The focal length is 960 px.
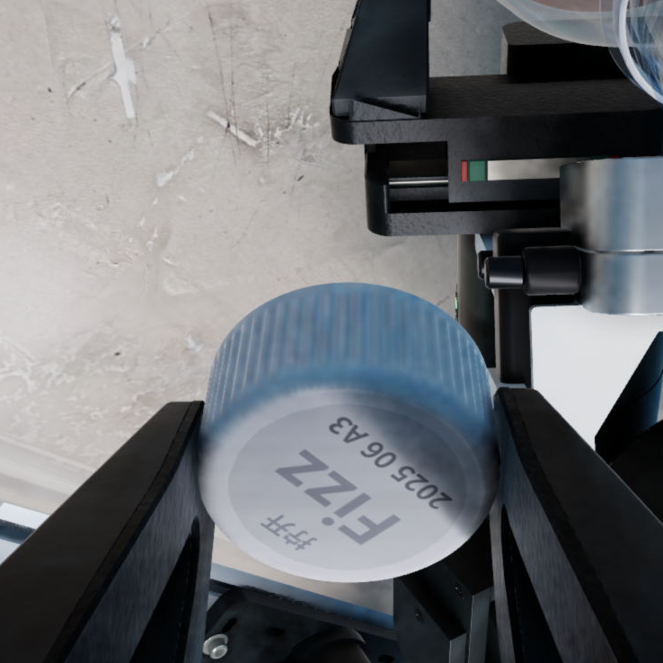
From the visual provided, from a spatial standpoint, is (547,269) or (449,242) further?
(449,242)

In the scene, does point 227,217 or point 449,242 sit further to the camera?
point 449,242

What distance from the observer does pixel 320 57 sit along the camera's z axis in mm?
372

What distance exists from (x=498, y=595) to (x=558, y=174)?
12.6 cm

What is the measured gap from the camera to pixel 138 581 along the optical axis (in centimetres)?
7.3

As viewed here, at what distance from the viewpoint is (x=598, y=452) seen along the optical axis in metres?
0.26

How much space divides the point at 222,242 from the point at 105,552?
0.33m

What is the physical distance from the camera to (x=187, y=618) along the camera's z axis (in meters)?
0.09

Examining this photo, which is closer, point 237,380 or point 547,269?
point 237,380

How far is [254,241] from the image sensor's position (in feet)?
1.33

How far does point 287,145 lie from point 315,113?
17mm

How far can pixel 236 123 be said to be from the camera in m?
0.37

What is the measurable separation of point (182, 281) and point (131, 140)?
0.07 metres

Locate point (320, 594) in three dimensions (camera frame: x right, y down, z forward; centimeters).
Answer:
(-0.6, 15.3, 56.8)

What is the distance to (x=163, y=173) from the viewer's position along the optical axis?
1.204 ft

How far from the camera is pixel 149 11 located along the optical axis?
32.9cm

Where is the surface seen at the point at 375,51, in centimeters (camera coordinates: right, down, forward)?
(0.9, -5.8, 19.7)
